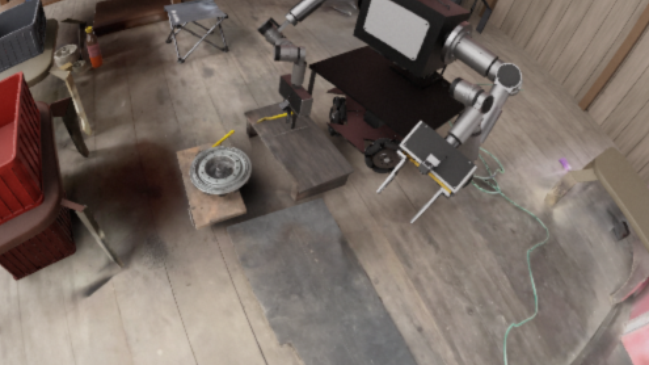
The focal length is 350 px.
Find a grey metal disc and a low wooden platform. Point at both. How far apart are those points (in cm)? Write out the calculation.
Grey metal disc: at (227, 173), depth: about 115.7 cm
Low wooden platform: at (323, 172), depth: about 124.4 cm
Difference in the image plane: about 32.7 cm
Depth difference = 124.4 - 115.7 = 8.7 cm
Straight-line distance = sqrt(difference in the image plane^2 + depth difference^2) = sqrt(32.7^2 + 8.7^2) = 33.8 cm
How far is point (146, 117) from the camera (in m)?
1.385
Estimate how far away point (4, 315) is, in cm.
85.9
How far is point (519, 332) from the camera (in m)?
1.133
